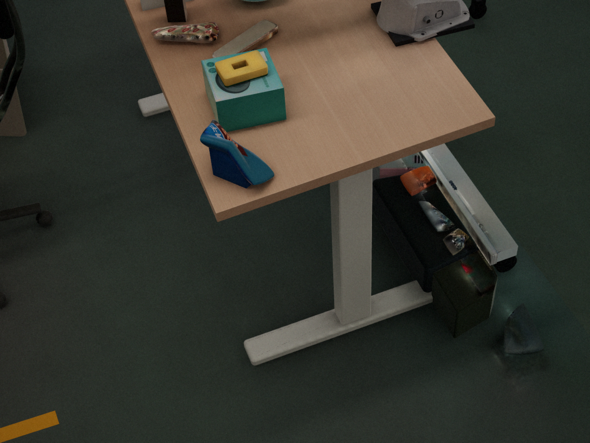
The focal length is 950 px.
Prompt: Checking: how far is the blue snack bag at (222, 154) from my camera right now, in meters?
Response: 1.93 metres.

Prompt: What is the distance between the camera and the flat case at (239, 45), in meters?
Response: 2.26 metres.

Prompt: What depth would a depth sensor at the camera report for the gold snack bag at (204, 31), in meters?
Response: 2.29 metres.

